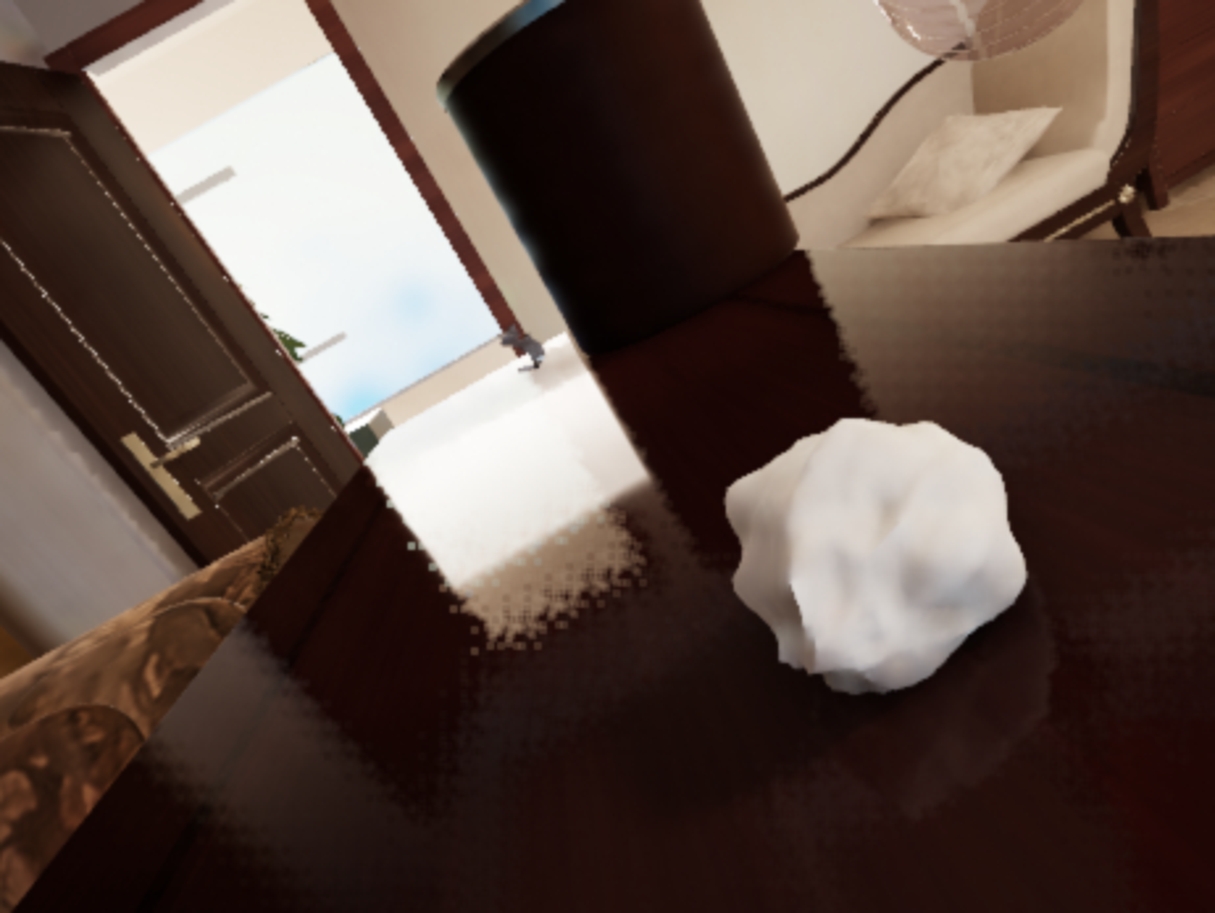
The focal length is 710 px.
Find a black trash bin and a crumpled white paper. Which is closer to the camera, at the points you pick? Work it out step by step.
Black trash bin: pixel (611, 217), depth ≈ 52.3 cm
Crumpled white paper: pixel (869, 561), depth ≈ 12.1 cm
Comparison: 12.1 < 52.3
Answer: crumpled white paper
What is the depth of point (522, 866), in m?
0.140
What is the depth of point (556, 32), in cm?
47.7
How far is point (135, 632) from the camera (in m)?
1.013
